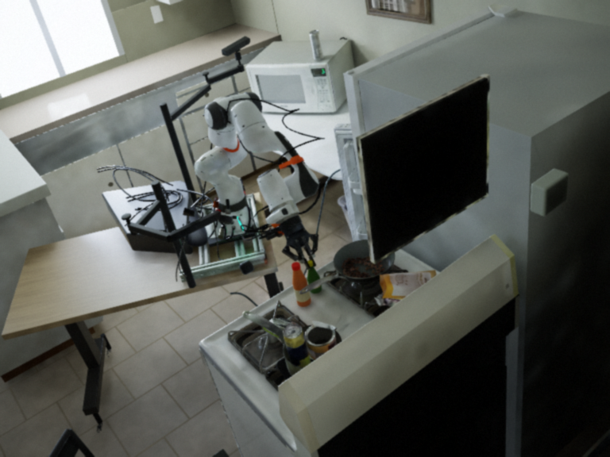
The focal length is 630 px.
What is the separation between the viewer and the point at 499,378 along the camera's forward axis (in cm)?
196.9

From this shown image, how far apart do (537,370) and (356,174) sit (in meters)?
1.238

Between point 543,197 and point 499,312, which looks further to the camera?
point 499,312

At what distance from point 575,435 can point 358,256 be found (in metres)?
1.193

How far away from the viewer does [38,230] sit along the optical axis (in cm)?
310.4

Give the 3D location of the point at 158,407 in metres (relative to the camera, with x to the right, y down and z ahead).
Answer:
(-0.707, 0.864, 3.055)

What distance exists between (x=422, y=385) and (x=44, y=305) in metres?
1.720

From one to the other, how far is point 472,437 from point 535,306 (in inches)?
18.72

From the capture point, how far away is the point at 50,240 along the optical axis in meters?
3.159

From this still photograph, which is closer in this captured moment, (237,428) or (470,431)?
(470,431)

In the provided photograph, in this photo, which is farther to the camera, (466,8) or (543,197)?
(466,8)

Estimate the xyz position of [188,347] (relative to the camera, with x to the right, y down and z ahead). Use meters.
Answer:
(-0.617, 0.629, 3.358)

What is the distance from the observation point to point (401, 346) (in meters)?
1.592

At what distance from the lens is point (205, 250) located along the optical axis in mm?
2722

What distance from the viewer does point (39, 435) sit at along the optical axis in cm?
303.9

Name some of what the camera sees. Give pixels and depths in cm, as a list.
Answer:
- pan (354, 249): 220.2 cm
- black folding chair (63, 447): 201.3 cm

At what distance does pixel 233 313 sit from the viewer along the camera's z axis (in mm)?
3512

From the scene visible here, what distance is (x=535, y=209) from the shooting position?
1503mm
